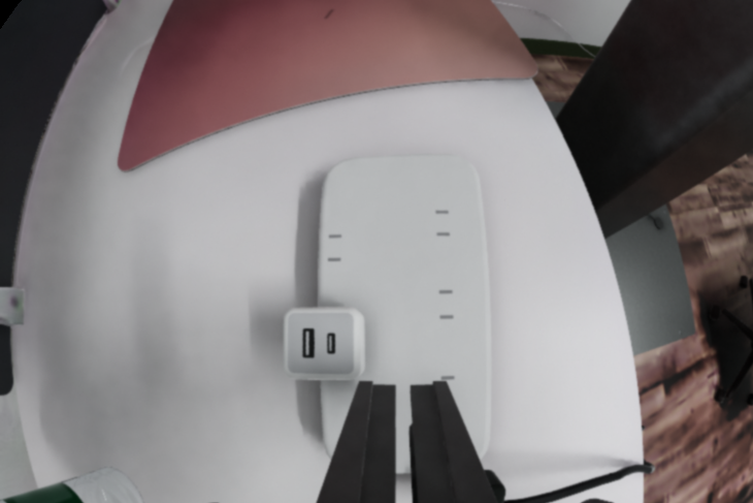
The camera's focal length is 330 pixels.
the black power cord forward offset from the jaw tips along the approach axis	0.9 cm
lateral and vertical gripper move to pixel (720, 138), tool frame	right: 27.0 cm, up: 14.9 cm
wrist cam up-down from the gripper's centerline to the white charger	up: 0.6 cm
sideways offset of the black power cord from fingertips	right: 6.7 cm
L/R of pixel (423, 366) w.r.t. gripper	right
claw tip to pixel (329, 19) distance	33.8 cm
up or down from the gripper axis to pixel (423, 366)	down
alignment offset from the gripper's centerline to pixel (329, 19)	left: 6.7 cm, up: 25.7 cm
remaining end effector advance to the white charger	3.2 cm
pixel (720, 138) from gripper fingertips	32.3 cm
